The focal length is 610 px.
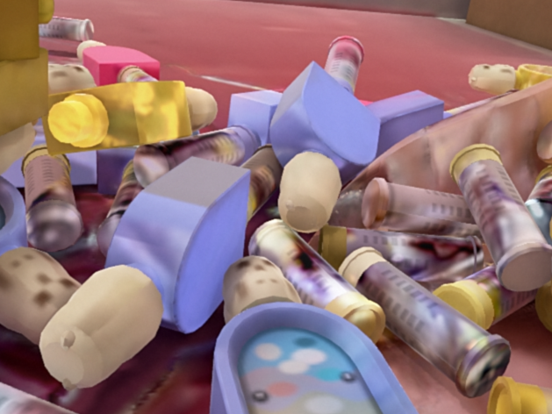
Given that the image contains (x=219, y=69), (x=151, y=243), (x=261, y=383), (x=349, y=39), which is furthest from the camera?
(x=219, y=69)

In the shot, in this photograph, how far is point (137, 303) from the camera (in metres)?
0.176

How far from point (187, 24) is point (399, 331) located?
27.96 inches

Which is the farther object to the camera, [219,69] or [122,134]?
[219,69]

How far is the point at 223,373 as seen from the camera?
16.4cm

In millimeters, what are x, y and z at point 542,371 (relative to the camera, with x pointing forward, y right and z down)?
(218, 97, 60)

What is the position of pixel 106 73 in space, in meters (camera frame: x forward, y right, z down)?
(0.473, -0.131, -0.103)

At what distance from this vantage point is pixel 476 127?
0.933 ft

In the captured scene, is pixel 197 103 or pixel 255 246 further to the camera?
pixel 197 103

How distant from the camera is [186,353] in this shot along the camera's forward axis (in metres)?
0.210

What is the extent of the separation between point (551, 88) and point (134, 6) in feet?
2.545

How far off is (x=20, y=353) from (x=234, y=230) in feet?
0.280

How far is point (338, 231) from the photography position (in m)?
0.257

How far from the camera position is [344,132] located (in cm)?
29.4

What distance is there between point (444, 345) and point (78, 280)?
143mm

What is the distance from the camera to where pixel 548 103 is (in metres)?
0.291

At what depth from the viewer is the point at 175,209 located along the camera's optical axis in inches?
7.98
